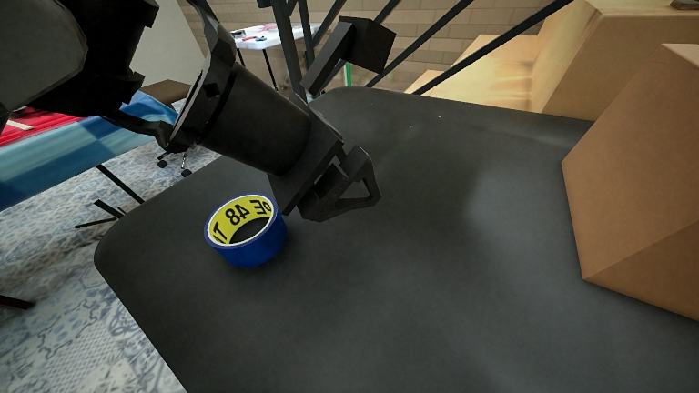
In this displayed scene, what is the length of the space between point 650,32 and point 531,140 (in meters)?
0.23

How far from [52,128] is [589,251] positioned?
122.8 cm

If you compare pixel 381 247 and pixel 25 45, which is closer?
pixel 25 45

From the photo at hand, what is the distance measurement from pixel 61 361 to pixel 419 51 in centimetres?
251.4

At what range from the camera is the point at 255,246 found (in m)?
0.24

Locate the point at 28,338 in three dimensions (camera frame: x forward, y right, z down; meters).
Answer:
(0.880, -1.369, 0.608)

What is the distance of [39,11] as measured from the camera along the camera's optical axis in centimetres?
6.0

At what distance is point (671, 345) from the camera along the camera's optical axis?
0.19 meters

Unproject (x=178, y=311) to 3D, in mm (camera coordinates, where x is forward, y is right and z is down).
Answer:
(236, -196, 132)

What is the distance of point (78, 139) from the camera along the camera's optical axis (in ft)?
2.10

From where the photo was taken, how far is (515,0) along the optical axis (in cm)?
115.2

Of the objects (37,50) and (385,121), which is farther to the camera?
(385,121)

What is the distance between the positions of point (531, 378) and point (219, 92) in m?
0.32

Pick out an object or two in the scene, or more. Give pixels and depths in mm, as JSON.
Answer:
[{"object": "blue tape roll", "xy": [221, 226], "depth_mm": 281}]

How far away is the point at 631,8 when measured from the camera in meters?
0.38

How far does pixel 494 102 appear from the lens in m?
0.64

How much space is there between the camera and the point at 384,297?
9.15 inches

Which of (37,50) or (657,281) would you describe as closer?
(37,50)
